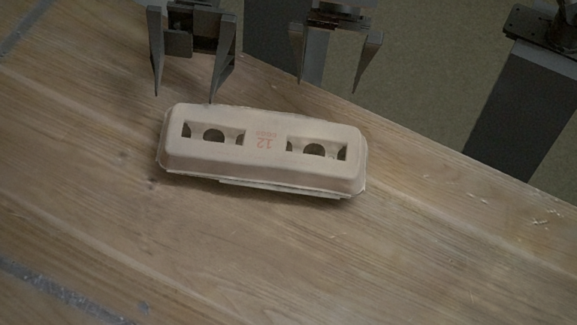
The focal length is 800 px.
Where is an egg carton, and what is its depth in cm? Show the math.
Location: (249, 150)
Endpoints: (160, 134), (367, 163)
Apparent size = sqrt((367 - 160)^2 + (163 - 134)^2) = 209 px
Physical size: about 29.3 cm
Distance = focal length * physical size / apparent size = 800 * 29.3 / 209 = 112.2 cm
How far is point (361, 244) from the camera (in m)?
1.12
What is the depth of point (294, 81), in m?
1.26
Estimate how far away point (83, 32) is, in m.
1.28
